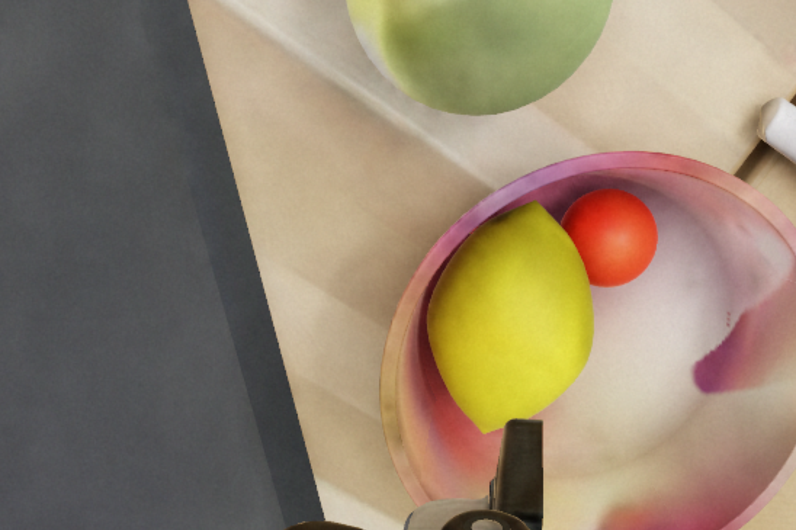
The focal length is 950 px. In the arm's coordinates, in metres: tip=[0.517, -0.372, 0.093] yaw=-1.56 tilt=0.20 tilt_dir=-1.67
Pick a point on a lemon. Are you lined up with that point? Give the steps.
Lemon: pixel (500, 334)
Going straight down, the gripper lands at: (572, 318)
Gap right in the picture ≈ -0.019 m
Gap up in the picture ≈ -0.004 m
Picture right, in the arm's axes = (cos(yaw), sin(yaw)) = (cos(-1.56), sin(-1.56)) = (0.011, -1.000)
Picture up, in the arm's axes = (-sin(yaw), cos(yaw)) = (1.000, 0.011)
Move = gap right * picture right + gap up * picture up = -0.019 * (0.011, -1.000) + (-0.004) * (1.000, 0.011) = (-0.004, 0.019) m
Goal = tip + move = (0.517, -0.372) + (-0.004, 0.019) = (0.513, -0.353) m
Distance to move = sqrt((-0.004)^2 + 0.019^2) = 0.019 m
Lined up (within 0.02 m)? 0.019 < 0.02, so yes
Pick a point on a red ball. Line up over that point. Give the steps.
Red ball: pixel (626, 240)
Going straight down, the gripper lands at: (572, 318)
Gap right in the picture ≈ 0.016 m
Gap up in the picture ≈ 0.019 m
Picture right, in the arm's axes = (cos(yaw), sin(yaw)) = (cos(-1.56), sin(-1.56)) = (0.011, -1.000)
Picture up, in the arm's axes = (-sin(yaw), cos(yaw)) = (1.000, 0.011)
Move = gap right * picture right + gap up * picture up = 0.016 * (0.011, -1.000) + 0.019 * (1.000, 0.011) = (0.019, -0.016) m
Goal = tip + move = (0.517, -0.372) + (0.019, -0.016) = (0.536, -0.388) m
Distance to move = sqrt(0.019^2 + (-0.016)^2) = 0.025 m
Lined up before moving (within 0.02 m)? 0.025 >= 0.02, so no
